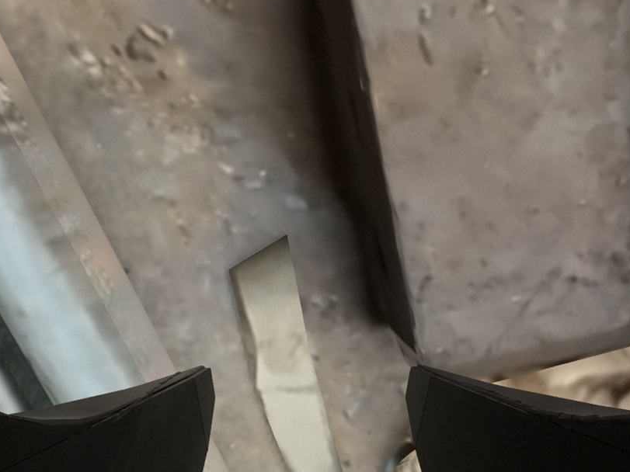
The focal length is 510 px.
(1) What's the depth of the beige-grey strip located at x=286, y=381 in this frame? Use inches.
Solution: 9.5 inches
(2) What's the spatial distance between pixel x=401, y=174 and the beige-grey strip located at x=286, y=381? Use inches.
Solution: 4.7 inches
(3) How far does the camera sit from pixel x=1, y=287? Use inches.
Solution: 7.0 inches
(4) Which object, pixel x=573, y=407 or pixel x=531, y=253, has more distance to the camera?
Solution: pixel x=531, y=253
